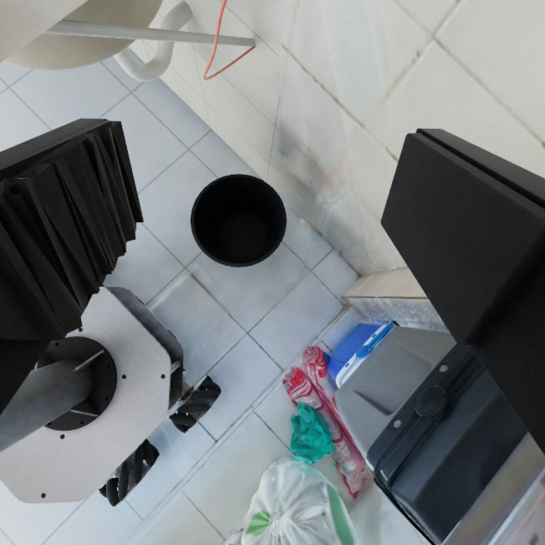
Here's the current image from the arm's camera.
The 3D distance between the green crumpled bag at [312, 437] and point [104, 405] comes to 25.5 inches.
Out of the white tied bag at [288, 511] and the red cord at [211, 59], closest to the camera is the red cord.
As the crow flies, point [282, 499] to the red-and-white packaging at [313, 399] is 11.6 inches.
